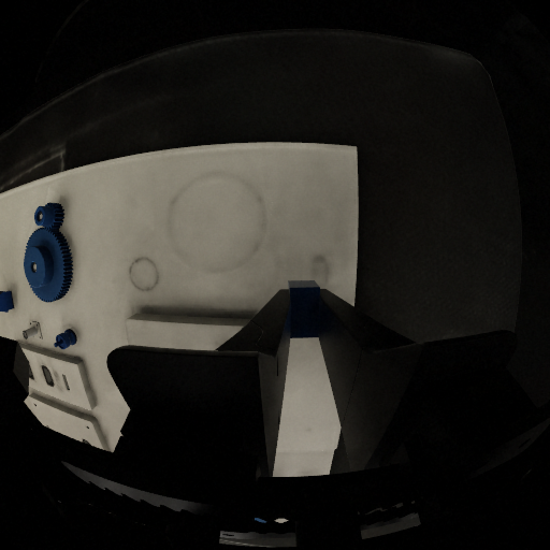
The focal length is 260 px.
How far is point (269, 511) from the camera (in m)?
0.025
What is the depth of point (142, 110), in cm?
14.9
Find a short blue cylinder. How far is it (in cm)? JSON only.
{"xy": [68, 334], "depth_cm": 16.4}
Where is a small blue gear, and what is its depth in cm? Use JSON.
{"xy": [54, 214], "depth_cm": 14.6}
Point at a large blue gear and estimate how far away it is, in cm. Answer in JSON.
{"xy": [49, 260], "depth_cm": 14.8}
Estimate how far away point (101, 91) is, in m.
0.144
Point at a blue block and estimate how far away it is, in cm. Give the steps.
Position in the image: (308, 323)
Edge pixels: (304, 280), (304, 338)
Size in pixels = 338 - 280 = 58 px
True size: about 2.4 cm
Depth = focal length * true size / size in pixels = 260 * 2.4 / 58 = 10.8 cm
